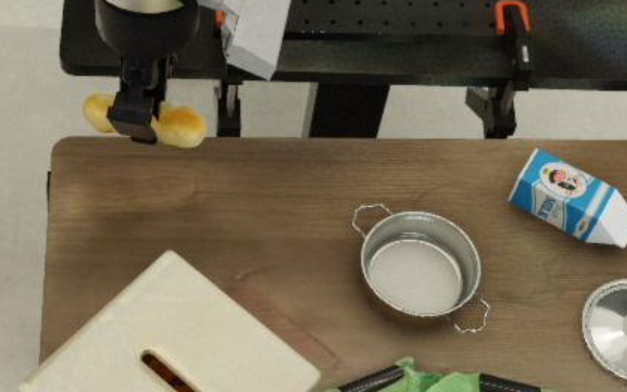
- viewer distance to the milk carton at 614,218: 1041 millimetres
- the steel pot lid at 612,339 range from camera: 1006 millimetres
- measured depth of the spot at pixel 408,66: 1142 millimetres
